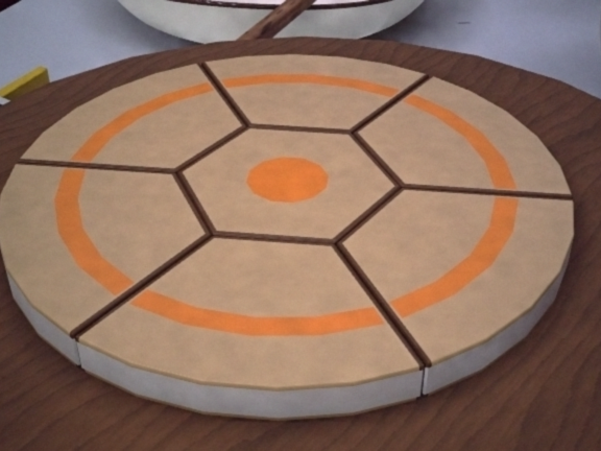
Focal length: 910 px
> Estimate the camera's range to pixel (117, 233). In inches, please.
The camera is 7.4 in from pixel (117, 233).
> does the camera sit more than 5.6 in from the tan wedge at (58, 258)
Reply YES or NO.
YES
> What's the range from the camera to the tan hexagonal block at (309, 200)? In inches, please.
Looks like 7.8 in.
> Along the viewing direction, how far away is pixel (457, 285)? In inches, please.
The depth is 6.9 in.
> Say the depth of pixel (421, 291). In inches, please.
Maybe 6.8 in.
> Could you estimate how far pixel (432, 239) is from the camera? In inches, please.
About 7.3 in.
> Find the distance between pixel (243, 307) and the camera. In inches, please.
Maybe 6.7 in.
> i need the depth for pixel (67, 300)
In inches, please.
Around 6.8 in.
